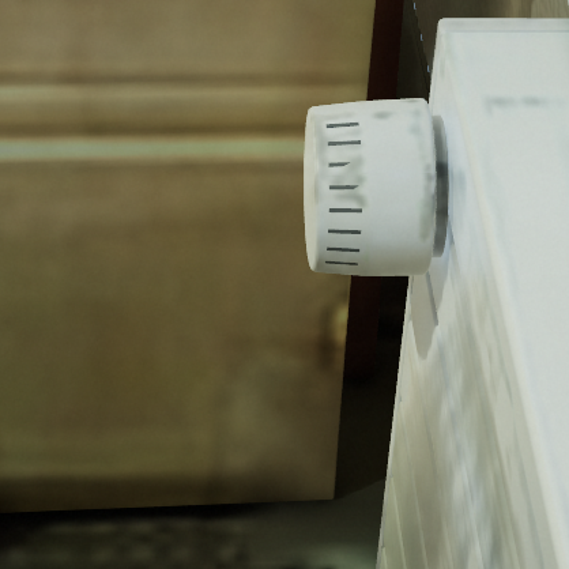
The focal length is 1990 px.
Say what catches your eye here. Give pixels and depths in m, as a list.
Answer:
- white dial (358, 159): 0.658 m

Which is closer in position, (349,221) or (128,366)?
(349,221)

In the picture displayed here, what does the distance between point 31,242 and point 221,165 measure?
4.88 inches

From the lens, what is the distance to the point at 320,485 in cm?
133.9

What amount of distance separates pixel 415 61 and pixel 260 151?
46.3 centimetres

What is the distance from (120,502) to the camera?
1.33 meters

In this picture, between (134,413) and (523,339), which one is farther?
(134,413)

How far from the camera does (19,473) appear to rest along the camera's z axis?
4.294 ft

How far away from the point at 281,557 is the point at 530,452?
30.90 inches

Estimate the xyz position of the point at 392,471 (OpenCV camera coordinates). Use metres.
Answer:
(0.045, 0.078, 0.824)

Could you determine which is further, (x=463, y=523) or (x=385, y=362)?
(x=385, y=362)

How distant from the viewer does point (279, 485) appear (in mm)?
1336

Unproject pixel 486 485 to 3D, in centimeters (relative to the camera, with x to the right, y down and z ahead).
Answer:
(6.2, 6.1, 60.8)

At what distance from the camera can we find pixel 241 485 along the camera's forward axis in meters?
1.33

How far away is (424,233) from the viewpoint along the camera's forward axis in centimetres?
66.3

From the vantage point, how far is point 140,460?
4.298ft

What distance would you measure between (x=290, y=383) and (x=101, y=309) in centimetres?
13.7

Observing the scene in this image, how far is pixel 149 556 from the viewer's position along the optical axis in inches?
51.56
